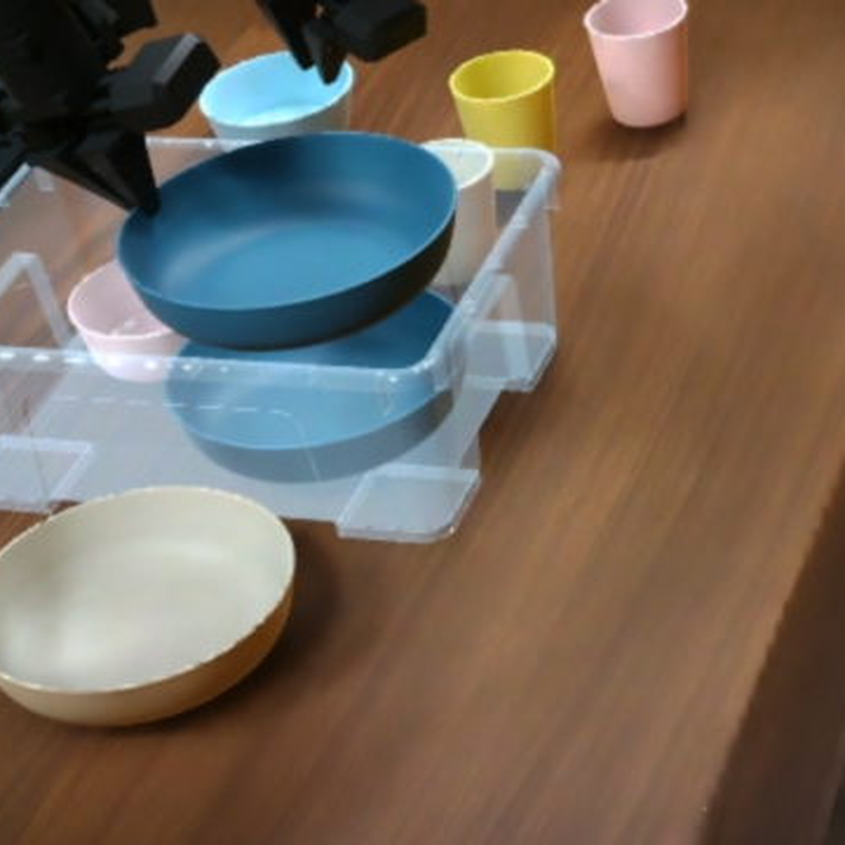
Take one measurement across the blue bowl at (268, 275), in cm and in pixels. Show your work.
Actual size ≈ 19.6 cm
Edges: (126, 275), (454, 210)
Apparent size = √((454 − 126)² + (275 − 210)²) = 334 px
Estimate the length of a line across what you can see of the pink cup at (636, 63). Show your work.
Actual size ≈ 6.8 cm
Edges: (596, 63), (687, 63)
Apparent size = 687 − 596 = 91 px
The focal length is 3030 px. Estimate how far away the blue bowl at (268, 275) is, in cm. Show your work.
Distance from the camera = focal length × actual size / apparent size = 3030 × 19.6 / 334 = 177.8 cm
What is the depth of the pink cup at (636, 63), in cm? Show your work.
Distance from the camera = focal length × actual size / apparent size = 3030 × 6.8 / 91 = 226.4 cm
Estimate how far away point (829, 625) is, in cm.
176.2
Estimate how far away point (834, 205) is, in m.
2.157
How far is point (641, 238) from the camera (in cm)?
215.9
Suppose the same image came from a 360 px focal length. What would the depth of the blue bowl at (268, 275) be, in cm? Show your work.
Distance from the camera = focal length × actual size / apparent size = 360 × 19.6 / 334 = 21.1 cm
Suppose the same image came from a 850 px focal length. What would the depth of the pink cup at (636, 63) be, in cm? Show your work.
Distance from the camera = focal length × actual size / apparent size = 850 × 6.8 / 91 = 63.5 cm
